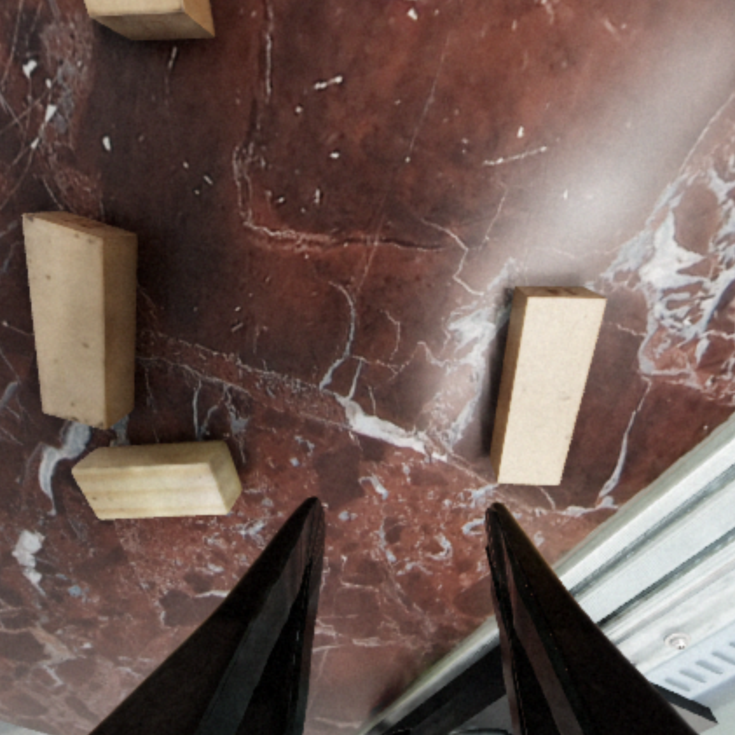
Vertical direction from the tool axis to the wood block seen at (91, 254) in wrist view:
up
the point at (458, 140) vertical offset from gripper line, end-effector frame:
up: 95 mm
left or right from the fingertips to the point at (458, 140):
right
the light wood block seen at (166, 473) L-R distance from jaws:
left: 96 mm
